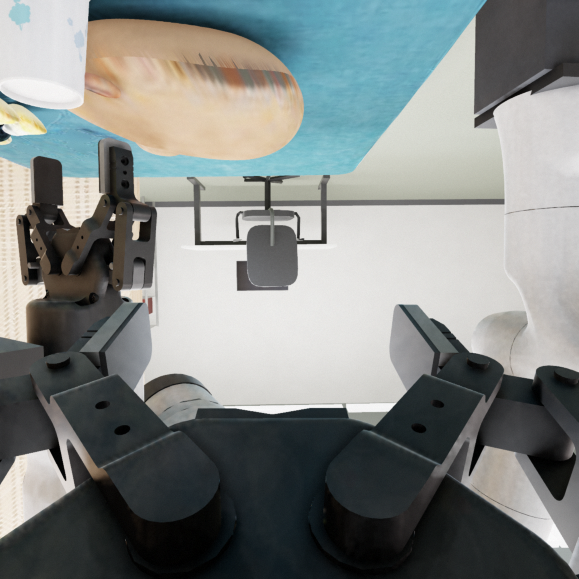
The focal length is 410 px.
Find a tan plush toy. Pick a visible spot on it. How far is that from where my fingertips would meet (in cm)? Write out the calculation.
Where the fingertips would meet: at (272, 321), depth ≈ 15.0 cm
Tan plush toy: at (146, 60), depth ≈ 32.1 cm
Forward = object depth − fingertip depth = 32.1 − 15.0 = 17.1 cm
Right of the fingertips ≈ -10.6 cm
Down from the fingertips ≈ -19.1 cm
Distance = √(forward² + right² + down²) = √(17.1² + (-10.6)² + (-19.1)²) = 27.7 cm
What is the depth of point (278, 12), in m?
0.346
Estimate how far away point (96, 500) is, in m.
0.062
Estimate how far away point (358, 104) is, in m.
0.547
